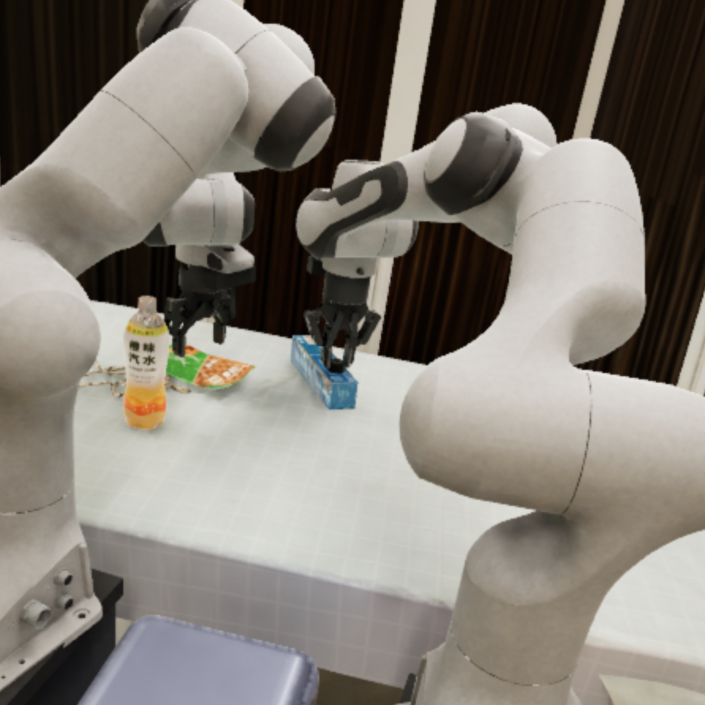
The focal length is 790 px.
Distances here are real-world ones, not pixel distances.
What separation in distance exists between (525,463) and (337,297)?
2.542ft

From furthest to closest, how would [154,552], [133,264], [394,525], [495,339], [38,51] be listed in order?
[133,264], [38,51], [394,525], [154,552], [495,339]

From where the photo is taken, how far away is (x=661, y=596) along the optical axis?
997mm

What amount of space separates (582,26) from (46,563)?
61.79 inches

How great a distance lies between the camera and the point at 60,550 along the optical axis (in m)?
0.770

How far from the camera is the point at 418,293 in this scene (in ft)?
5.789

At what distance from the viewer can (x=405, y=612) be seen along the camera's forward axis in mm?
945

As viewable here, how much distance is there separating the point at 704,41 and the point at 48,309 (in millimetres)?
1392

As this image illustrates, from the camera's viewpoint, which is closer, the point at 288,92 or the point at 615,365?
the point at 288,92

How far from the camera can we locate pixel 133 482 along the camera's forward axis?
1.073 meters

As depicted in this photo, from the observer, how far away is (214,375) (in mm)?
1344

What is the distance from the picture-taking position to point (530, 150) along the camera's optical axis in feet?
2.469

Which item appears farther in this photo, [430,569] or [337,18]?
[337,18]

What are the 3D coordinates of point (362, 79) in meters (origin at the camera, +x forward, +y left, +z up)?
(1.636, -0.021, 0.555)

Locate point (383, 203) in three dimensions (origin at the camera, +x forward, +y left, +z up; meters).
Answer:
(0.996, -0.039, 0.186)

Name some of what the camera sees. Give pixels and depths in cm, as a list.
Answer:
- blue long box (309, 367): 141.9 cm
- orange drink bottle (146, 392): 118.1 cm

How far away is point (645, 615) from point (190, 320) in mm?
812

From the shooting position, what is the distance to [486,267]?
186.7 cm
